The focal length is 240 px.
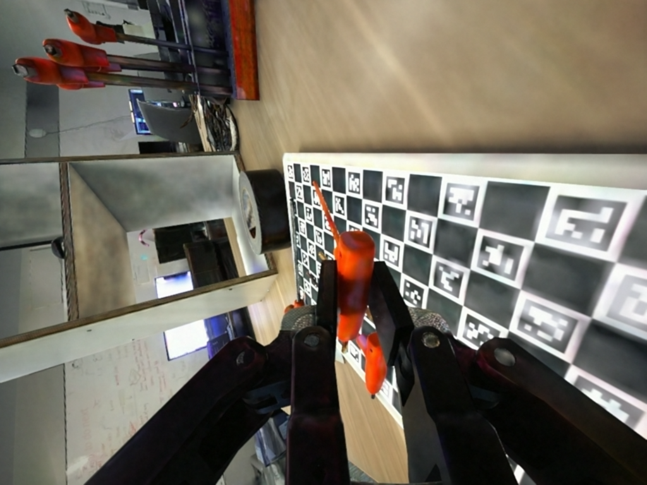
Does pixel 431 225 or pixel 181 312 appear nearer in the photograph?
pixel 431 225

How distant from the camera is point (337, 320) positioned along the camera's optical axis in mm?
80

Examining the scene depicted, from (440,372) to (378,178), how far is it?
4.53 inches

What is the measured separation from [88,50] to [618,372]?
1.587 feet

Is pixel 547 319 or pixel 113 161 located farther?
pixel 113 161

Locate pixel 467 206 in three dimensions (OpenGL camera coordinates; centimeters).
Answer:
(6.3, 1.6, -10.6)

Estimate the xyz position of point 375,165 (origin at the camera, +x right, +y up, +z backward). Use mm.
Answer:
(32, 48, -151)

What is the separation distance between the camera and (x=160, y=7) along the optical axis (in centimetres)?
49.3

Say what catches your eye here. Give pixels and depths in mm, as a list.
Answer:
- orange handled small tools [348,251]: 91 mm
- orange handled hex drivers [66,74]: 275 mm

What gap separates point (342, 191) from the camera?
0.620 feet

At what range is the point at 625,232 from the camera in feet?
0.225

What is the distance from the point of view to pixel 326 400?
5.7 centimetres

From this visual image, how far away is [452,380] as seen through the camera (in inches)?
2.39

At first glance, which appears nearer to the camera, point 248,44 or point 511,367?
point 511,367

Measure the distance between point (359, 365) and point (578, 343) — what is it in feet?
0.578

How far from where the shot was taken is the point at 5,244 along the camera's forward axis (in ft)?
1.849

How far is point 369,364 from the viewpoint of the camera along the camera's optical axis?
18.4 centimetres

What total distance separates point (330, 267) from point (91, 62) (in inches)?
15.38
